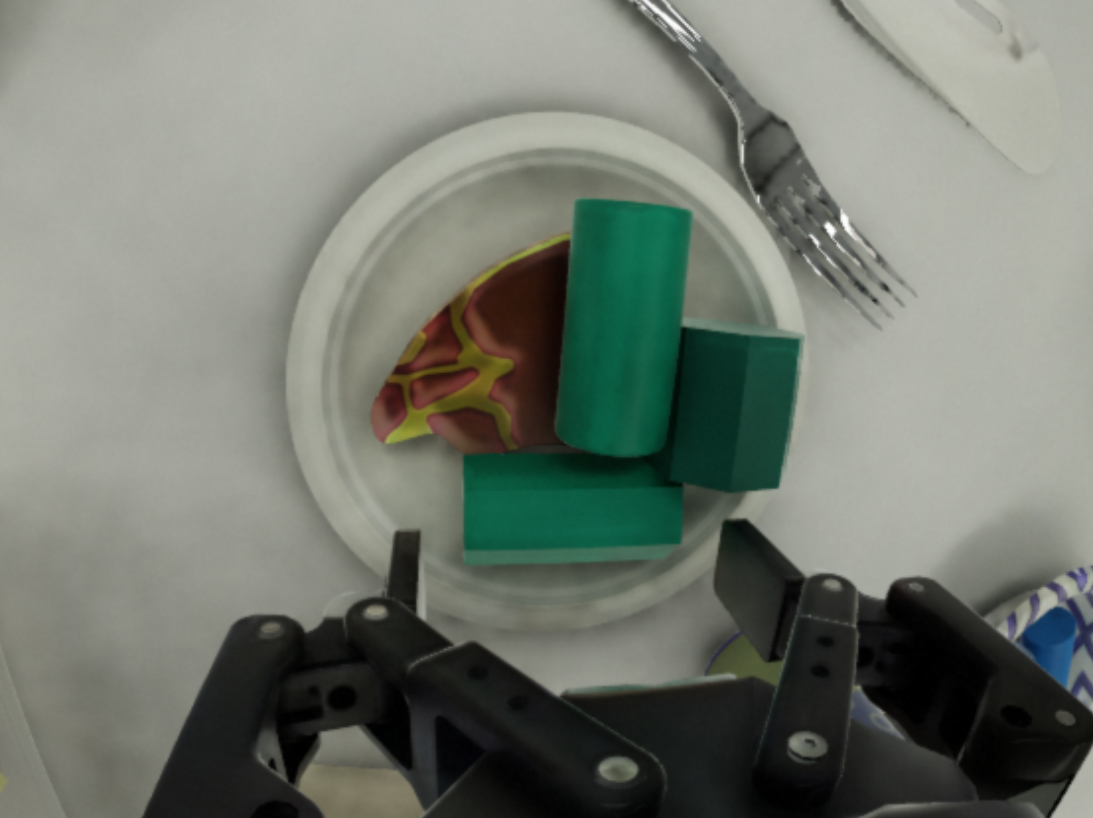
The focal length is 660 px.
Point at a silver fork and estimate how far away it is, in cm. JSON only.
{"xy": [762, 152], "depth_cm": 17.2}
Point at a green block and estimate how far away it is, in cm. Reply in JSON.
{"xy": [758, 399], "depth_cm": 15.2}
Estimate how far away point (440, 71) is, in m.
0.17
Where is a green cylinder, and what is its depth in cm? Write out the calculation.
Pixel: (612, 269)
Opposite edges: (612, 455), (633, 201)
Size in the image = √((633 − 612)² + (455 − 201)²) = 255 px
Physical size ≈ 6.0 cm
Depth = focal length × physical size ÷ size in the image = 660 × 6.0 ÷ 255 = 15.5 cm
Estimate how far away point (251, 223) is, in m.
0.18
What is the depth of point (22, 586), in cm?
20.5
